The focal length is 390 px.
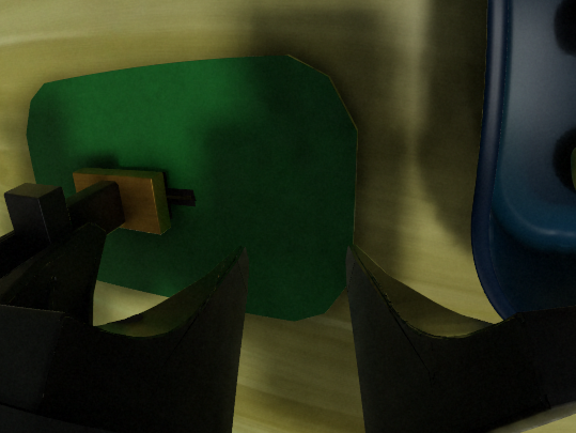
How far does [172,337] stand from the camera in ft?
0.223

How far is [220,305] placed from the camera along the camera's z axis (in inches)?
4.11

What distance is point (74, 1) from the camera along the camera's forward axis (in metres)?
0.168

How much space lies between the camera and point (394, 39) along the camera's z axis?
0.450 ft

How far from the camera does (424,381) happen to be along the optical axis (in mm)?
59

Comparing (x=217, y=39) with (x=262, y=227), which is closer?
(x=217, y=39)

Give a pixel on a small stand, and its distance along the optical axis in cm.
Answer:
[107,199], 17.5 cm

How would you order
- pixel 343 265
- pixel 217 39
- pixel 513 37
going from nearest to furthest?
pixel 513 37 < pixel 217 39 < pixel 343 265

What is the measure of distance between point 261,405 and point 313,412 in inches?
1.52

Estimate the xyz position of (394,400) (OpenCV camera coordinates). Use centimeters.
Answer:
(2.4, 4.1, 7.8)

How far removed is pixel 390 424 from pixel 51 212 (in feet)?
0.457

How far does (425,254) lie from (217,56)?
0.429ft

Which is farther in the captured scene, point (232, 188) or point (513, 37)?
point (232, 188)

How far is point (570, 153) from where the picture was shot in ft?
0.423

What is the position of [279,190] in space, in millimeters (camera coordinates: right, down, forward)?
(-4, -12, 174)

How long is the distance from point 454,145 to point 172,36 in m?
0.135

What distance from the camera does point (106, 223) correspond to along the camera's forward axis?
0.576 feet

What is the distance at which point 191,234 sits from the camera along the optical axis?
19.9 centimetres
